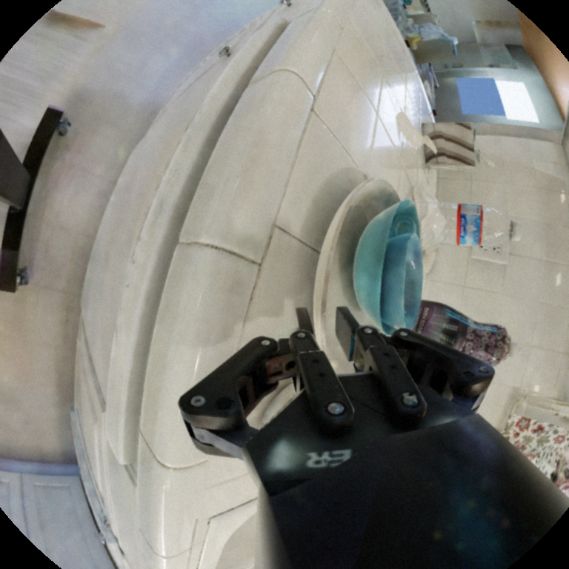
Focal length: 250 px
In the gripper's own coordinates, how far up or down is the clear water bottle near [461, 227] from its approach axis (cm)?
6.9 up

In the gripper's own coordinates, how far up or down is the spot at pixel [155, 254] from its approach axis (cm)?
4.4 up

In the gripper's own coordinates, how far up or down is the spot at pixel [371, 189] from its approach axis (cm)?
9.9 up

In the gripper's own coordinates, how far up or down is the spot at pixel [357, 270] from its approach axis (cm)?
2.2 up

